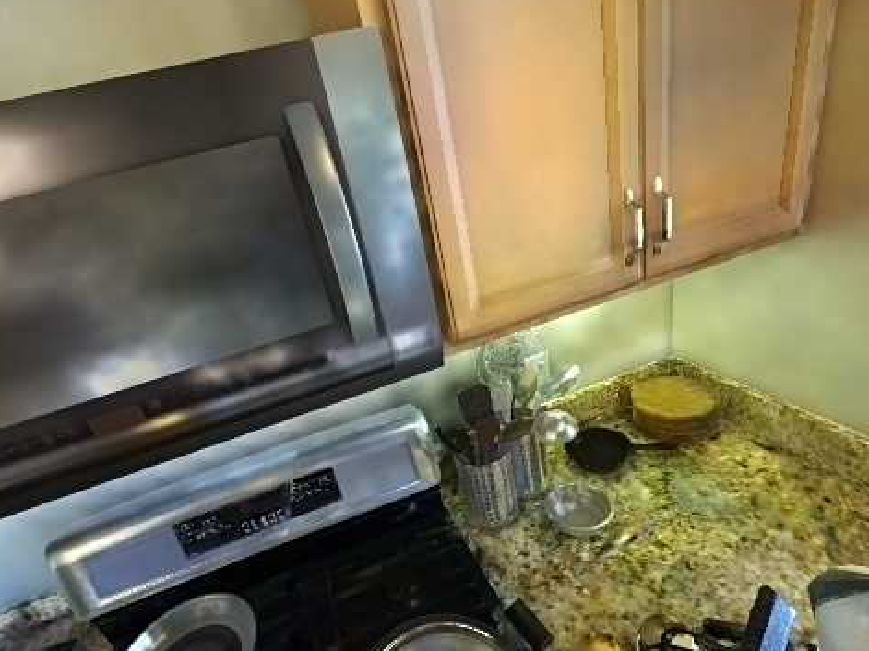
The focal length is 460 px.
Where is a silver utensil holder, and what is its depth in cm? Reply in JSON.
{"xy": [499, 519], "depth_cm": 103.9}
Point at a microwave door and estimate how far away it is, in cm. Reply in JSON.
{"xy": [130, 244], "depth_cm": 48.3}
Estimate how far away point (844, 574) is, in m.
0.46
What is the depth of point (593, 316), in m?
1.18
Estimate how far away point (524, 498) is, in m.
1.08
